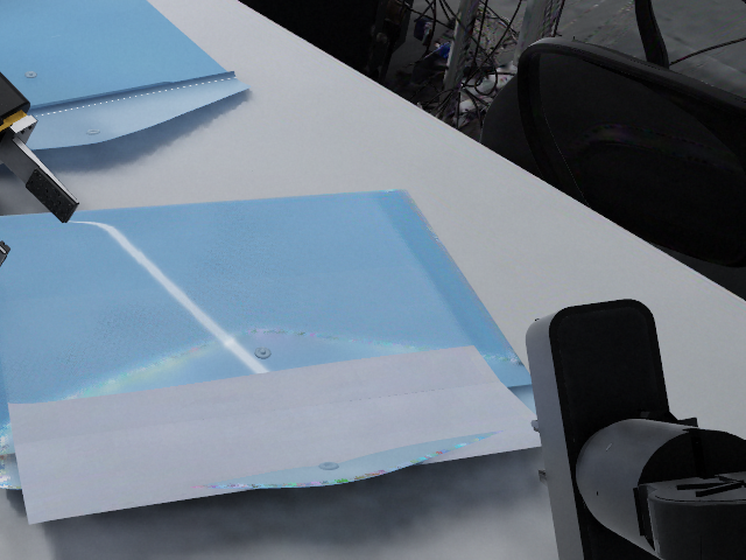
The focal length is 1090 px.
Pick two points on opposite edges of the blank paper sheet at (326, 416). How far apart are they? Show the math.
Physical size ≈ 30.2 cm
Opposite edges: (17, 464), (508, 388)
Size in pixels = √((508 − 17)² + (464 − 388)²) = 497 px
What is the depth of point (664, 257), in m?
0.847
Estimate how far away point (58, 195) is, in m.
0.759
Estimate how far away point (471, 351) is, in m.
0.721
